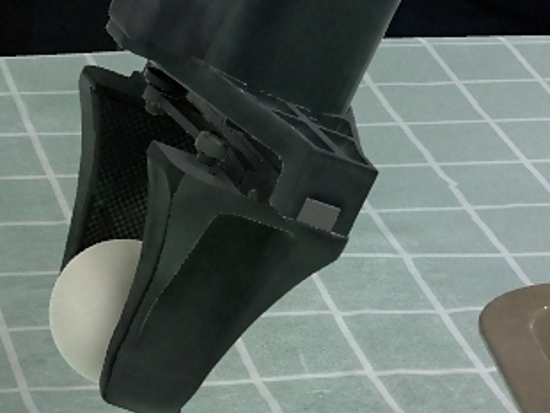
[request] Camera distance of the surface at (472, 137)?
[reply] 115.3 cm
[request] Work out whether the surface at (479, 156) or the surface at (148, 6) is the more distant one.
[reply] The surface at (479, 156)
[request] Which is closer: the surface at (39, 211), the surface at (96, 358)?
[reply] The surface at (96, 358)
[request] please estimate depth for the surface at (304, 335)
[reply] 95.3 cm
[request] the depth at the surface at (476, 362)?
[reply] 94.5 cm
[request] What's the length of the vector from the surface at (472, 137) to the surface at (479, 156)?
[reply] 2.3 cm
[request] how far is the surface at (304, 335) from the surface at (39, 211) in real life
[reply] 14.5 cm
